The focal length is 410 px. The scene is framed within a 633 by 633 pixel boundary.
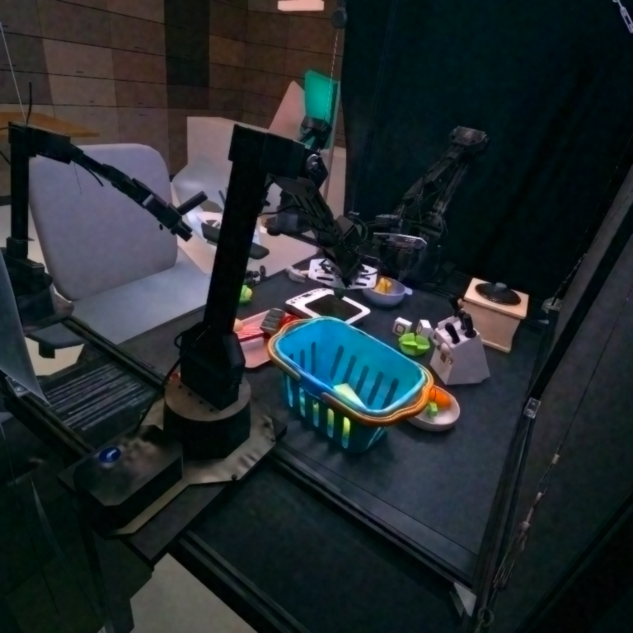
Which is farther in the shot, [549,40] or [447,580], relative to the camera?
[549,40]

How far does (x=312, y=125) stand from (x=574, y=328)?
1.087m

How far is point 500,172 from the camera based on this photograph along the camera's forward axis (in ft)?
4.251

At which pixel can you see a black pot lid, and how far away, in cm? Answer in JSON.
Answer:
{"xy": [504, 297], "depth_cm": 103.3}

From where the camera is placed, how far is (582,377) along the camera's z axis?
557 millimetres

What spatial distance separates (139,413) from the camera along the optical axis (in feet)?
2.288

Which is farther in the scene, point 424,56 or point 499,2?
point 424,56

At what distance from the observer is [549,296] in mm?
1307

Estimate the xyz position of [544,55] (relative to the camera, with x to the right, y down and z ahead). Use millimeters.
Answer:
(611, -699, 1097)

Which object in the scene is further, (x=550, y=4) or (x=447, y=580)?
(x=550, y=4)

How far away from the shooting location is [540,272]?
4.237ft

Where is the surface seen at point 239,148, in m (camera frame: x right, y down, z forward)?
(-0.091, -0.197, 0.482)

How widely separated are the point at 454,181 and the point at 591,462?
1.066m

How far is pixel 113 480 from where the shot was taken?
489 mm

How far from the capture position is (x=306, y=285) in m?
1.203

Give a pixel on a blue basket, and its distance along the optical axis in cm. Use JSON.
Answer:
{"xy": [365, 433], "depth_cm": 63.9}

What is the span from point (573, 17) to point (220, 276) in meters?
1.170

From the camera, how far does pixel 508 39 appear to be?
3.721ft

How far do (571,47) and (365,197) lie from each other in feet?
2.343
